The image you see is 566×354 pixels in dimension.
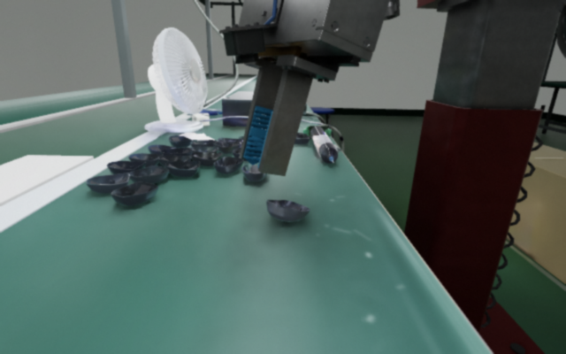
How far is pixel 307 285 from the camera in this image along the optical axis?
8.78 inches

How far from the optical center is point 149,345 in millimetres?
173

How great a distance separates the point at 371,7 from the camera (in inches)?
7.75

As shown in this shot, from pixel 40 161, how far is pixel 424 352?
540 mm

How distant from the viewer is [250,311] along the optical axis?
0.199 meters

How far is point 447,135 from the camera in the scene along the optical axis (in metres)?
0.540

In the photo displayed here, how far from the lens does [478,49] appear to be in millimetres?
483

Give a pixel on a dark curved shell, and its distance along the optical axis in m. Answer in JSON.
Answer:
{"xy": [107, 180], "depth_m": 0.382}

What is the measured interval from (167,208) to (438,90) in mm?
517

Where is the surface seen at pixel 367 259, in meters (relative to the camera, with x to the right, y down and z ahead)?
(0.067, 0.065, 0.254)

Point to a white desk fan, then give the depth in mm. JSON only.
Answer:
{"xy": [187, 74], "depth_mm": 661}

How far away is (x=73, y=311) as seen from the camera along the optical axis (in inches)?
7.67

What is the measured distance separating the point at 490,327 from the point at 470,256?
33.5 centimetres

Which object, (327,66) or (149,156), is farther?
(149,156)

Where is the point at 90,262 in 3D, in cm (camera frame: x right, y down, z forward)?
(-14.5, 6.5, 24.3)

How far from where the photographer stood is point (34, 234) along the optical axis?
28.0cm

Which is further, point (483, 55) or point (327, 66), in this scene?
point (483, 55)

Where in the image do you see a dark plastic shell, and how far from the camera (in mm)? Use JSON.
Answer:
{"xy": [287, 211], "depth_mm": 289}

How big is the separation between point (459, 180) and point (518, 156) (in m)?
0.099
